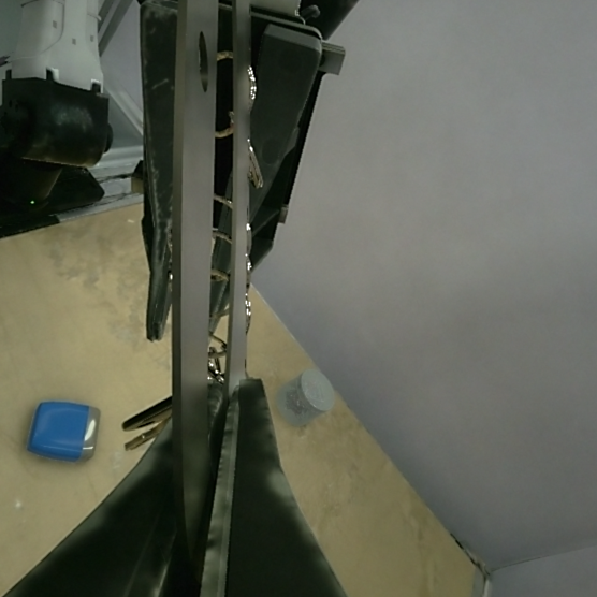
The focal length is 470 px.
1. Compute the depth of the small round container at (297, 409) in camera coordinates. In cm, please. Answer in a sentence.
I'd say 58.3 cm.
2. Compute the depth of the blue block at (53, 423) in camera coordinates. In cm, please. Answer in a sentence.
I'd say 38.9 cm.
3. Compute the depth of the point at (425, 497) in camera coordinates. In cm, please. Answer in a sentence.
I'd say 75.7 cm.
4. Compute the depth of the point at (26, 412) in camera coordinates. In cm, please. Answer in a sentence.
I'd say 39.9 cm.
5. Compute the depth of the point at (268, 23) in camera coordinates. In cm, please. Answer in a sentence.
I'd say 17.2 cm.
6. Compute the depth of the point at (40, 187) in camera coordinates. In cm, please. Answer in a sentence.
I'd say 46.5 cm.
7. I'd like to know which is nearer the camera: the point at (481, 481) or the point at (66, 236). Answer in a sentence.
Pretty sure it's the point at (66, 236).
